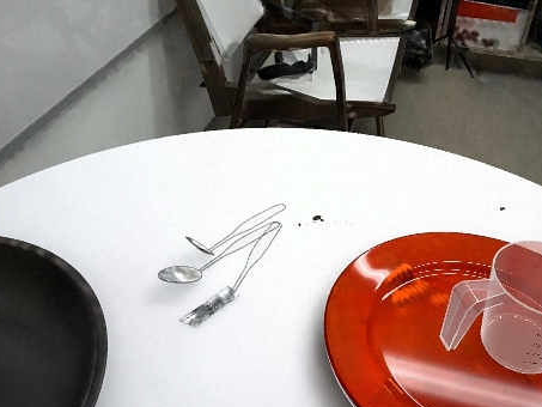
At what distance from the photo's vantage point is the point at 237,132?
781 mm

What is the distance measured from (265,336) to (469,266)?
21.1 cm

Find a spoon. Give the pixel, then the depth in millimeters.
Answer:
(186, 272), 572 millimeters

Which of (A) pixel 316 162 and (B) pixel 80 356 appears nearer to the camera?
(B) pixel 80 356

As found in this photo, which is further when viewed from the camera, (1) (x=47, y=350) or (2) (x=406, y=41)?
(2) (x=406, y=41)

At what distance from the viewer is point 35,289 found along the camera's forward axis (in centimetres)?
52.4

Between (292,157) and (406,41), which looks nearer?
(292,157)

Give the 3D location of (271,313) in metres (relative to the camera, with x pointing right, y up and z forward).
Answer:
(0.000, -0.101, 0.536)

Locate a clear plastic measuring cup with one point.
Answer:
[533, 299]

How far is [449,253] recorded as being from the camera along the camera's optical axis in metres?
0.565

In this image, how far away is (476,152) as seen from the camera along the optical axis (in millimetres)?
2072

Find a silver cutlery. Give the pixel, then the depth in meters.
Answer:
[239, 230], 0.618 meters

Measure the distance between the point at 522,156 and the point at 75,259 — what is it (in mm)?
1848

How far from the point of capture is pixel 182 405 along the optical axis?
18.21 inches

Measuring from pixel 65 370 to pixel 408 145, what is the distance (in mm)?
496

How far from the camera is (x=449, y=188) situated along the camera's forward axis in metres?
0.687

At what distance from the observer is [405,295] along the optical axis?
0.533 meters

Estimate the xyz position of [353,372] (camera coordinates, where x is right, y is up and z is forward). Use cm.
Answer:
(6.5, -13.2, 45.2)

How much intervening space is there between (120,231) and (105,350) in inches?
8.21

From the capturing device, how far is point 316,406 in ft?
1.514

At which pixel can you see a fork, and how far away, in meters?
[254,257], 0.585 meters
